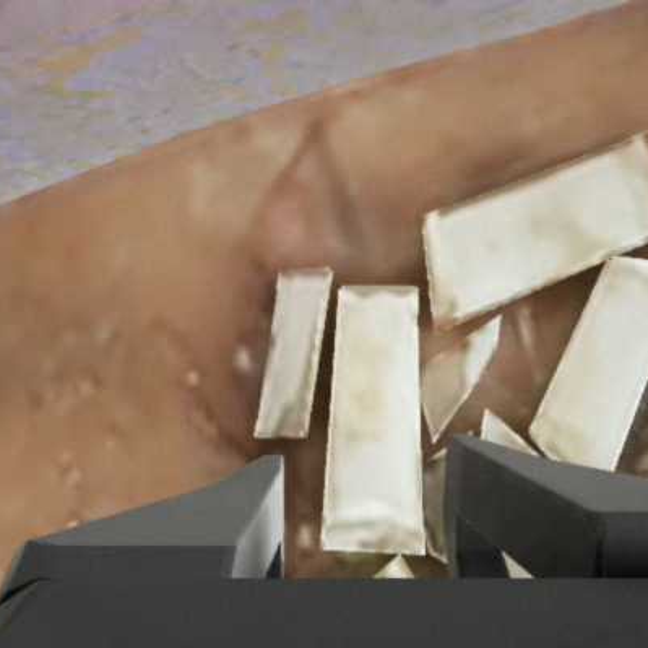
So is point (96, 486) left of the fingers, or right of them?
left
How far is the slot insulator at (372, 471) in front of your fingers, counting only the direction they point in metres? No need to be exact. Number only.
0.01
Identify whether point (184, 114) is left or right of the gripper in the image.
left
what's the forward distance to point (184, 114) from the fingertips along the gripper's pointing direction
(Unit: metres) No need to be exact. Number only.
0.22
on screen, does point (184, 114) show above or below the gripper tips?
above
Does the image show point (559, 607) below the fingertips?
yes
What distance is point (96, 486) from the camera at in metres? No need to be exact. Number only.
0.20
